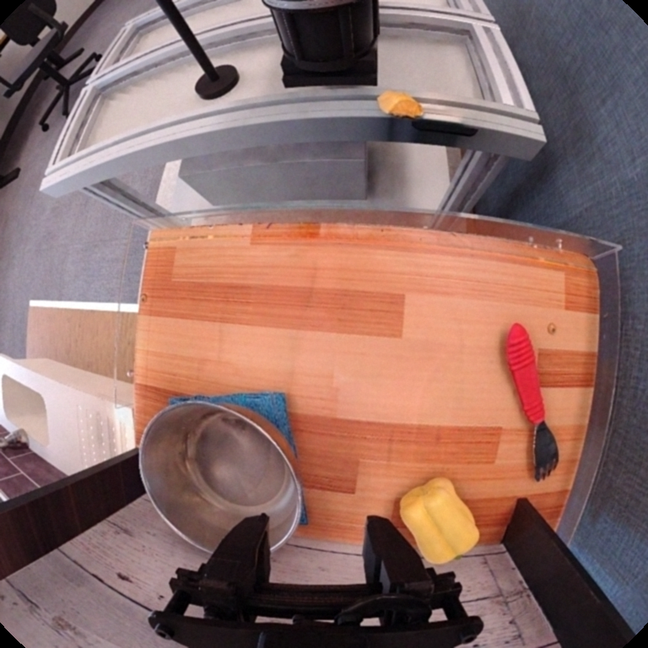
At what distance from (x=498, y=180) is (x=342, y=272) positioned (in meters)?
0.542

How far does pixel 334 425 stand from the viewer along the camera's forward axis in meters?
0.209

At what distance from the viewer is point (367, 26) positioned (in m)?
0.164

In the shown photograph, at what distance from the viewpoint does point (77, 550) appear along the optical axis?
0.118m

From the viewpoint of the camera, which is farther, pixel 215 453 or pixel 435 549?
pixel 215 453

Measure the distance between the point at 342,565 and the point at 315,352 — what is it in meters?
0.163

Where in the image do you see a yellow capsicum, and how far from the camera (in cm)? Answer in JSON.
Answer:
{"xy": [442, 542], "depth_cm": 15.4}

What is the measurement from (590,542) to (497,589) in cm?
16.4

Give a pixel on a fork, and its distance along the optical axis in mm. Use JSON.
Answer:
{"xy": [548, 450], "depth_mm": 177}

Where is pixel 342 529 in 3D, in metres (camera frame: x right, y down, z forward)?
(0.014, 0.163, 0.203)

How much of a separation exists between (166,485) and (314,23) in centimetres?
37.2

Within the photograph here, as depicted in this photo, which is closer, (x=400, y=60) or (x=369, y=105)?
(x=369, y=105)

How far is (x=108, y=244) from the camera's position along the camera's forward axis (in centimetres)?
91.0

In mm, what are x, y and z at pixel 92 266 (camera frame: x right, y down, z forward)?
(-891, -222, 918)

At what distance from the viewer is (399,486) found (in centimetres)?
19.9

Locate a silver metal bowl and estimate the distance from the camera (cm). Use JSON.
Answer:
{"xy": [233, 468], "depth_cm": 21.0}

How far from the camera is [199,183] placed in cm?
51.8

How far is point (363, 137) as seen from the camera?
0.835 feet

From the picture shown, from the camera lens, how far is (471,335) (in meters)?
0.198

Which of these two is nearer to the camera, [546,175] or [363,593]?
[363,593]
